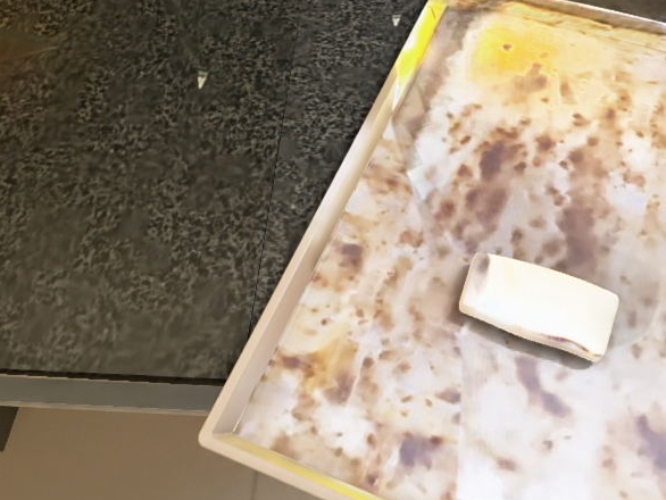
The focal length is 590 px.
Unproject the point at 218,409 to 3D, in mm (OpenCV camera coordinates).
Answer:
(-90, 126, 470)

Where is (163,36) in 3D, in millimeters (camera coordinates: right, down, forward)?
(-208, -262, 735)

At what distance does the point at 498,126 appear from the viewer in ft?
2.069

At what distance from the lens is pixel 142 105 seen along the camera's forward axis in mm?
678

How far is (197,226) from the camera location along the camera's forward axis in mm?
589

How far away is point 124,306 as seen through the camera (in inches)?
21.58

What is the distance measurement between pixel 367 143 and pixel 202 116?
19.2 cm

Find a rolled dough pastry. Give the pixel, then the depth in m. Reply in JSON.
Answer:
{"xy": [572, 302], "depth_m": 0.492}

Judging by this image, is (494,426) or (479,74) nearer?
(494,426)

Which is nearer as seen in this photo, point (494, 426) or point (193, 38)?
point (494, 426)

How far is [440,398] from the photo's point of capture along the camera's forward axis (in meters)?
0.484

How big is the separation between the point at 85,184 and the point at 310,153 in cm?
23.5

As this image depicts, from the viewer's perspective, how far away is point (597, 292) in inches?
19.62

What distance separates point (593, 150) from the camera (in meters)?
0.608

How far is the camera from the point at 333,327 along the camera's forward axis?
0.522 meters

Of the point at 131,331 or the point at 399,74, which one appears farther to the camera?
the point at 399,74

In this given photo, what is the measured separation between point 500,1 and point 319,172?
33.3cm

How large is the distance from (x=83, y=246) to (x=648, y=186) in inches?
22.14
